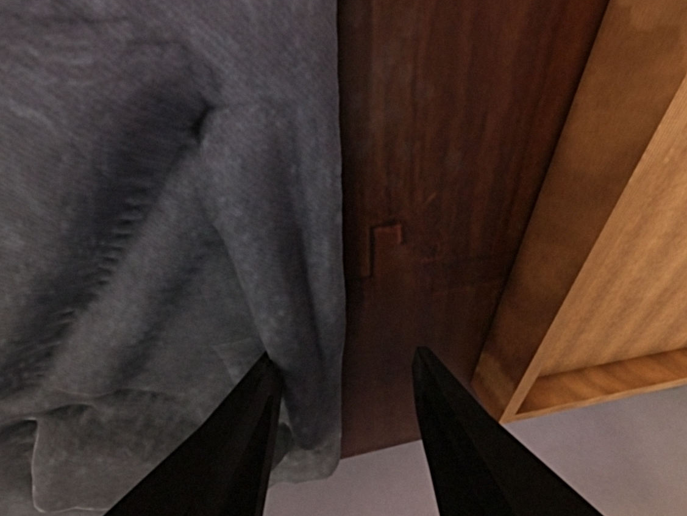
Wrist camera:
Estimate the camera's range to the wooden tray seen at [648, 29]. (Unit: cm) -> About 6.1 cm
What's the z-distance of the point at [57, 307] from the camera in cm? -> About 6.2 cm
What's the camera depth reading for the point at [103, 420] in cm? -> About 9.0 cm
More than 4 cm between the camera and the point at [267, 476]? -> Yes
